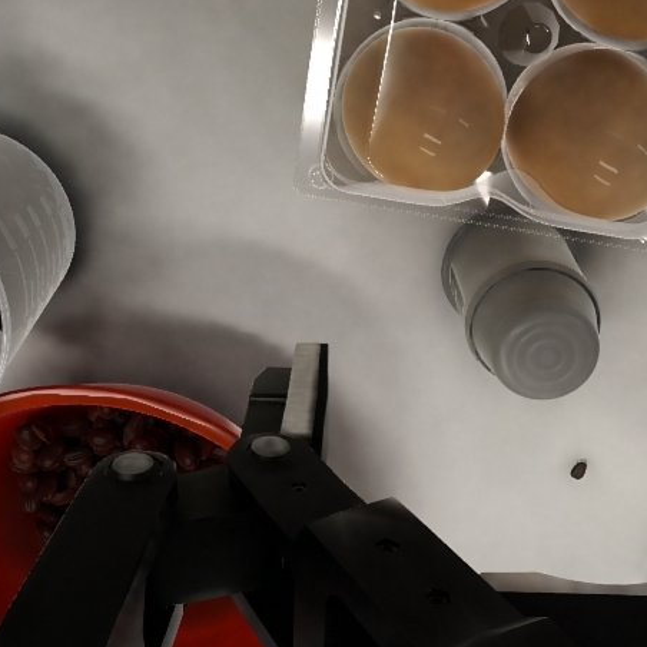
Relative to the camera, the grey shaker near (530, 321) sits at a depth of 21.6 centimeters.
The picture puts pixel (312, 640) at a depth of 10.0 centimeters.
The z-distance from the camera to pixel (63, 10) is 26.0 centimeters.
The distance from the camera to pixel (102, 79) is 26.8 centimeters.
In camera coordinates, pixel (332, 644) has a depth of 9.8 centimeters.
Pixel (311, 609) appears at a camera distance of 9.8 centimeters.
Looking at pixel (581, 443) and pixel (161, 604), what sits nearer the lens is pixel (161, 604).
